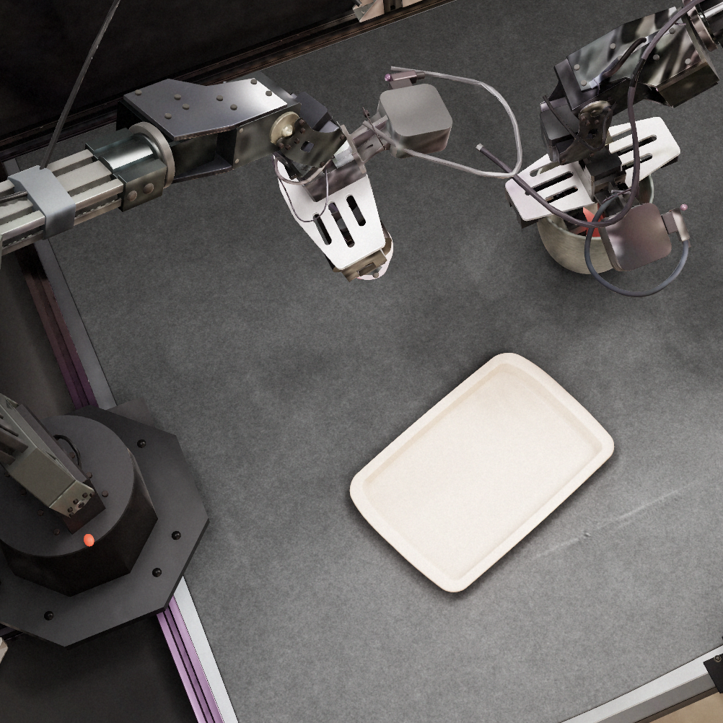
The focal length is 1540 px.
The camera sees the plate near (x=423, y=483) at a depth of 1.3 m.
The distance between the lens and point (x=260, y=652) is 1.3 m.
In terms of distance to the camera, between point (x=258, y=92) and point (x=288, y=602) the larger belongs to point (x=288, y=602).
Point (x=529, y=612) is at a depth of 1.3 m.
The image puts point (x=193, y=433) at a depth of 1.4 m.
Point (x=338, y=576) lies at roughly 1.3 m from the camera.
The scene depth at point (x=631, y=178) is 1.3 m.
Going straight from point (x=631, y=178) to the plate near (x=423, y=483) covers 0.3 m.
